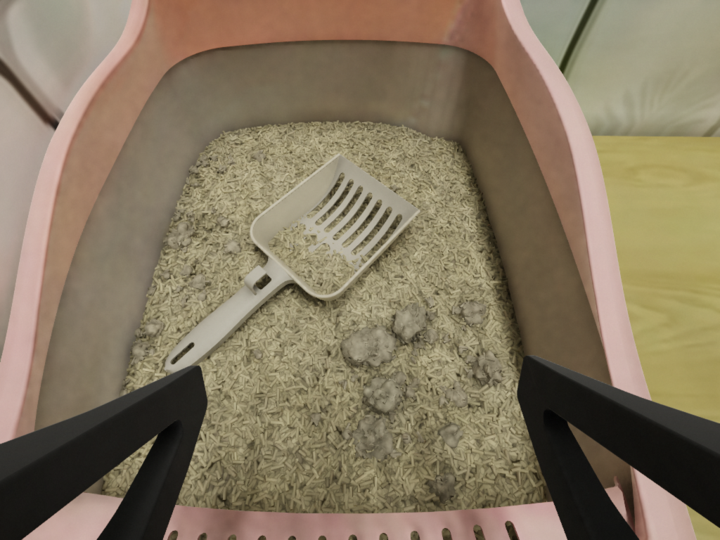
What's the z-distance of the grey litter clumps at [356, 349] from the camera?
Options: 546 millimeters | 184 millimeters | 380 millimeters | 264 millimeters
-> 264 millimeters
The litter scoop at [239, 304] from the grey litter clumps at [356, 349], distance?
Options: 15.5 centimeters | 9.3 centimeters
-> 9.3 centimeters
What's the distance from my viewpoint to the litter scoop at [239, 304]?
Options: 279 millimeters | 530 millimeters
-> 279 millimeters
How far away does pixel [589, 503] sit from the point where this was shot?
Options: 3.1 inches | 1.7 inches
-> 3.1 inches
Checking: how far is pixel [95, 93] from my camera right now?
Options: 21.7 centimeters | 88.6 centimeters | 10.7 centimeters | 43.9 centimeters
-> 21.7 centimeters
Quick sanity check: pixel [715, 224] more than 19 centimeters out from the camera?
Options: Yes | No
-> Yes
